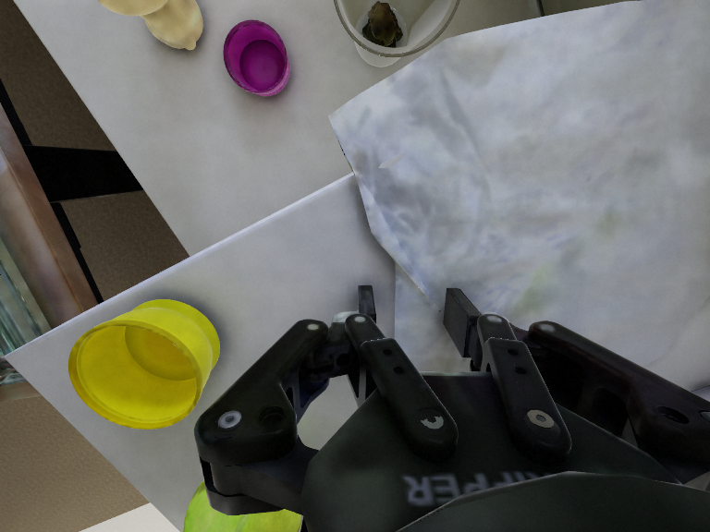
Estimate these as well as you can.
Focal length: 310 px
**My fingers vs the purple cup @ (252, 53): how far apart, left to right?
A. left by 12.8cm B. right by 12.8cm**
A. left by 12.8cm

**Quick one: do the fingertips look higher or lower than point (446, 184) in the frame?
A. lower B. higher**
A. lower

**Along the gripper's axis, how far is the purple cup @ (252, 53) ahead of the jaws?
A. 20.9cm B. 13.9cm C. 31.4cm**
A. 20.9cm

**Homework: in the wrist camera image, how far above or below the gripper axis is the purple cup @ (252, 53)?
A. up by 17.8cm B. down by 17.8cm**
A. up by 17.8cm

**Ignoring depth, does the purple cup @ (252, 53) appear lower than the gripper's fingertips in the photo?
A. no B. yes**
A. no

